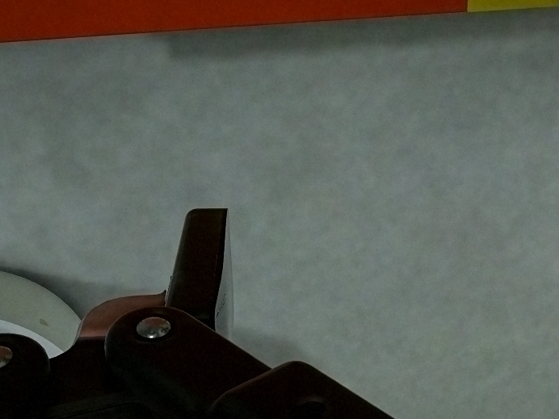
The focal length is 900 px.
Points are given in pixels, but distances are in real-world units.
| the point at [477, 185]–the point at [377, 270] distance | 4.4cm |
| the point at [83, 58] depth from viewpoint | 26.0cm |
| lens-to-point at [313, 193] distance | 28.9cm |
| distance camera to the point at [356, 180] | 28.9cm |
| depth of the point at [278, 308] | 30.4cm |
